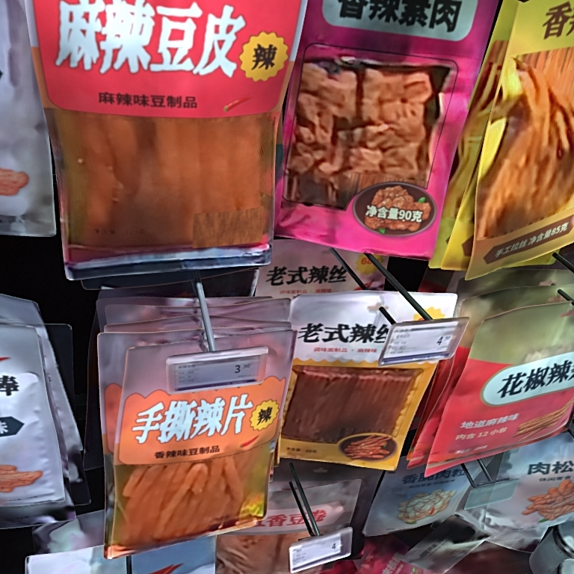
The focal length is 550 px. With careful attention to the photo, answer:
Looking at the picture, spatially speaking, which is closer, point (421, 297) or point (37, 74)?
point (37, 74)

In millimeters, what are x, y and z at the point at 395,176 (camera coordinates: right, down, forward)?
(103, -105, 518)

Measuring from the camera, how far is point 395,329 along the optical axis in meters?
0.450

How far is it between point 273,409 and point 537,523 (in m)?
0.727

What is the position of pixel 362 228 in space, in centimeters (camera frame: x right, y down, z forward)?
(7.5, -5.8, 54.4)

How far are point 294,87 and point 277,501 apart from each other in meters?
0.578

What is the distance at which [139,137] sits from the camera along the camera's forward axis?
382mm

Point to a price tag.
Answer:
(235,370)

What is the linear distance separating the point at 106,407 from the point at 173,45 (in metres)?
0.309

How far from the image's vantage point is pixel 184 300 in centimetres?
51.5

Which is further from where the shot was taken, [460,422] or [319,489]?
[319,489]

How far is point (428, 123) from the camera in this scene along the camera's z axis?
49.3 cm

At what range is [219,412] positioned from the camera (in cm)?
51.1

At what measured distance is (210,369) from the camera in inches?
16.68

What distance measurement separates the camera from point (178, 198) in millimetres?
420

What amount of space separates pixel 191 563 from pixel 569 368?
1.749 feet

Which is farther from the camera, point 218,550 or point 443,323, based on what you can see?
point 218,550

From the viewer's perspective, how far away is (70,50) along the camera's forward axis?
338 millimetres
